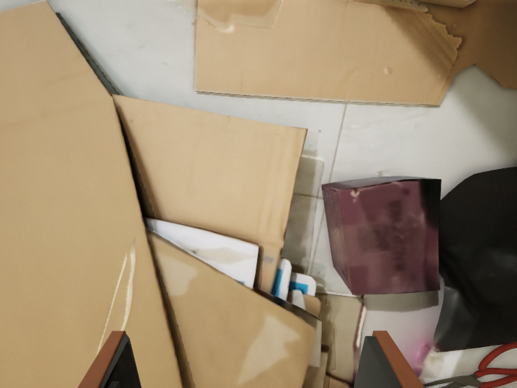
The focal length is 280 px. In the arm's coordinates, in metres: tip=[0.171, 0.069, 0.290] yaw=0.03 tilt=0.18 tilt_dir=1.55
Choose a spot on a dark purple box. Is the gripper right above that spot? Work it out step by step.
Dark purple box: at (392, 241)
Going straight down, the gripper lands at: (242, 197)
Offset right in the image ≈ 0.171 m
Offset up in the image ≈ -0.047 m
Image right, in the arm's axes = (cos(yaw), sin(yaw)) = (cos(0.03), sin(0.03)) = (1.000, 0.030)
Image up, in the arm's axes = (-sin(yaw), cos(yaw)) = (-0.030, 1.000)
Move = offset right * image right + offset up * image up = 0.171 * (1.000, 0.030) + (-0.047) * (-0.030, 1.000) = (0.172, -0.042) m
Goal = tip + move = (0.171, 0.069) + (0.172, -0.042) = (0.343, 0.027) m
Length of the move = sqrt(0.172^2 + (-0.042)^2) = 0.177 m
Lined up (within 0.02 m)? 0.177 >= 0.02, so no
